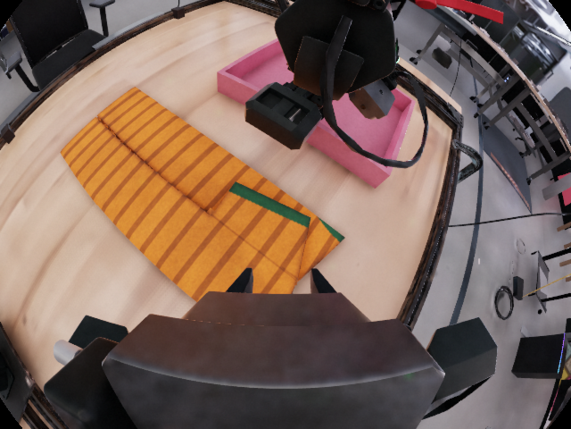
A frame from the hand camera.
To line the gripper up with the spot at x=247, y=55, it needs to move 2.3 inches to the left.
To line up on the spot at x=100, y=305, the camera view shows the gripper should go down.
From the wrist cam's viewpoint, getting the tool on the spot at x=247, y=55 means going up.
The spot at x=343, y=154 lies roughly 7.9 inches from the fingertips.
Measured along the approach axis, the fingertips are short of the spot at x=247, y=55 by 10.7 inches.
